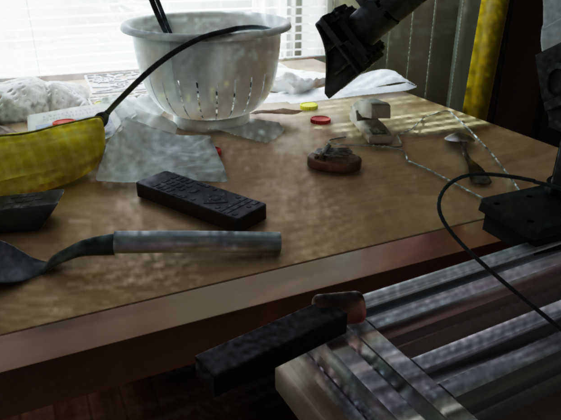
Input: Would you say the paper sheet near (173, 156) sits under 50cm away from the camera?
Options: Yes | No
Output: No
Input: Out of the bent wire near (443, 177) and the black spatula near (15, 268), which is closer in?
Options: the bent wire | the black spatula
Output: the black spatula
Input: In this picture, how far from the camera is the black long remote control near (166, 183)?
Options: 66cm | 133cm | 94cm
Output: 66cm
Input: From this vantage point, how far off is the surface at (368, 315)?
Options: 11cm | 22cm | 6cm | 41cm
Output: 41cm
Input: how far the yellow post near (489, 40) from the black long remote control near (166, 183)
Options: 103cm | 209cm | 423cm
Output: 103cm
Input: Give the depth of the surface at (379, 43) relative to the camera.
Options: 90cm | 55cm
Output: 90cm
Input: Does the yellow post near (489, 40) fall at a range of less than 100cm from the camera?
Options: Yes | No
Output: No
Input: depth of the surface at (381, 128) relative to the surface at (145, 308), how much more
Options: 57cm | 38cm
Output: 38cm
